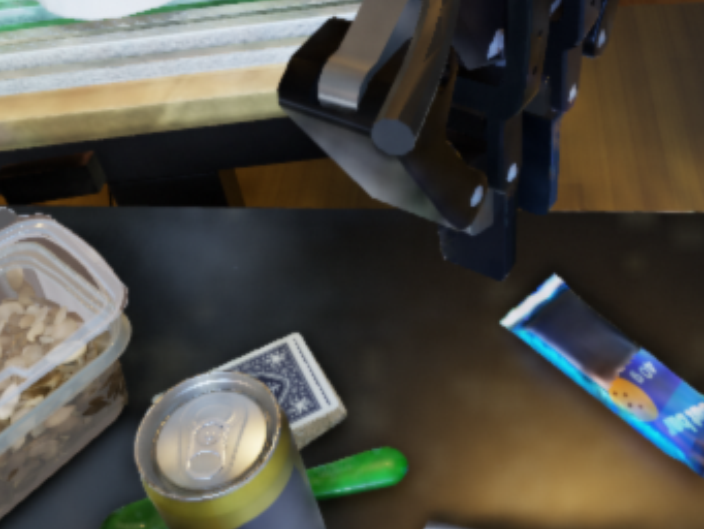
1. distance camera the point at column 595, row 164
Approx. 1699 millimetres.
2. distance camera the blue snack packet at column 595, row 339
Approx. 478 millimetres.
3. distance camera the drink can at column 226, row 472
Approx. 310 millimetres.
4. distance camera the green spoon at column 329, row 484
Approx. 451 millimetres.
5. distance camera the point at column 290, row 19
Approx. 644 millimetres.
6. distance camera the point at column 525, row 151
Approx. 242 millimetres.
